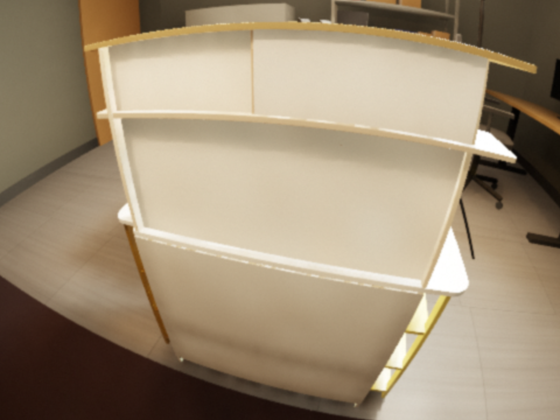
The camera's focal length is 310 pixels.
- Which one is more in the foreground, the surface at x=411, y=378 or the surface at x=230, y=223? Use a full sentence.
- When the surface at x=411, y=378 and the surface at x=230, y=223 are compared by distance to the camera, the closer is the surface at x=230, y=223.
- Say how far the surface at x=260, y=175 is from the surface at x=411, y=378. Use a full sentence.
- The vector from the surface at x=260, y=175 to the surface at x=411, y=378 has a length of 0.88 metres.
- Can you tell how far the surface at x=260, y=175 is from the camera? Use a full sentence.
- From the lens, the surface at x=260, y=175 is about 0.49 metres away.
- Let me know the depth of the surface at x=334, y=405. Use a full sentence.
- From the viewpoint of this photo, the surface at x=334, y=405 is 0.81 metres away.
- Kindly provide the distance between the surface at x=70, y=251 and the surface at x=230, y=223. Use a full sentence.
- The distance from the surface at x=70, y=251 to the surface at x=230, y=223 is 1.30 metres.
- how far away is the surface at x=119, y=245 from the camera in this shot
Use a full sentence.
- The distance from the camera to the surface at x=119, y=245 comes out to 1.42 metres.
- Q: distance between the surface at x=334, y=405 and the surface at x=119, y=245? Use a full sentence.
- The estimated distance from the surface at x=119, y=245 to the surface at x=334, y=405 is 1.25 metres.
